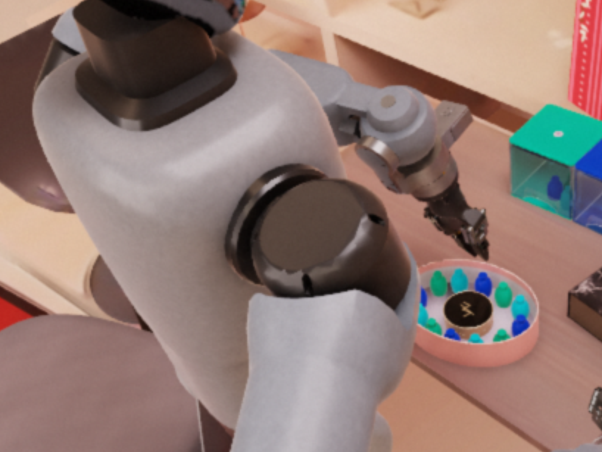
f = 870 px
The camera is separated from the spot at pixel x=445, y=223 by 4.0 ft.
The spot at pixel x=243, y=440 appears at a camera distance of 1.8 ft.
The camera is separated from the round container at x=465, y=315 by 4.2 ft.
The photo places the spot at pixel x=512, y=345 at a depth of 4.0 ft.
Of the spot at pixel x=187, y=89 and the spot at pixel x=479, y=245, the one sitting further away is the spot at pixel x=479, y=245.
